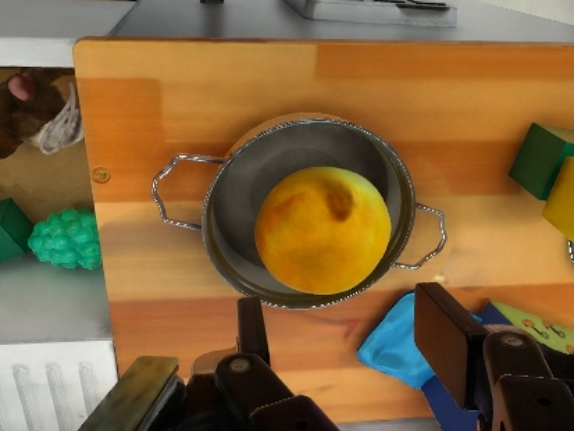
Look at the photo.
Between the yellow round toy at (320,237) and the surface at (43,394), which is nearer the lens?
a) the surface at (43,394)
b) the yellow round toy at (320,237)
b) the yellow round toy at (320,237)
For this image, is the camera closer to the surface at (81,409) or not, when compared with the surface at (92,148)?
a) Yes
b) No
b) No
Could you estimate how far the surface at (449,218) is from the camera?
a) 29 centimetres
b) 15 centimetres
a) 29 centimetres
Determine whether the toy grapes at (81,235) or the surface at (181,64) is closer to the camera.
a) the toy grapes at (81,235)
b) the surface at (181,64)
b) the surface at (181,64)
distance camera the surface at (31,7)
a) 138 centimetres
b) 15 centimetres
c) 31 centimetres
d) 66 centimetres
c) 31 centimetres
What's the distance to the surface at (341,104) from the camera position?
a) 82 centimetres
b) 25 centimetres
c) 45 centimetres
b) 25 centimetres
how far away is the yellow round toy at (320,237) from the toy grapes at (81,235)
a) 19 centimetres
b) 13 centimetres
a) 19 centimetres
